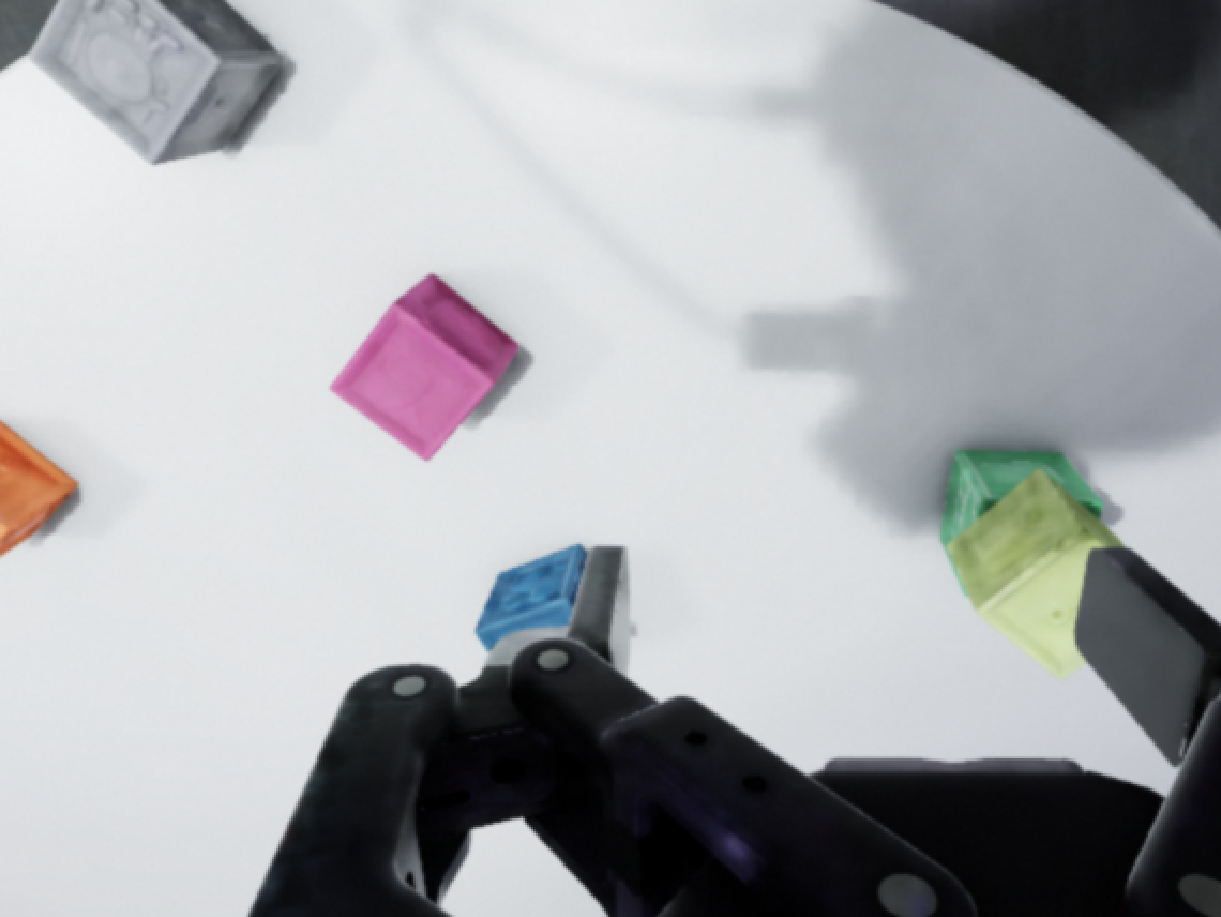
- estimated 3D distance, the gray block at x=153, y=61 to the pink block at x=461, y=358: 15.6 cm
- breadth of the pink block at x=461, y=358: 5.3 cm
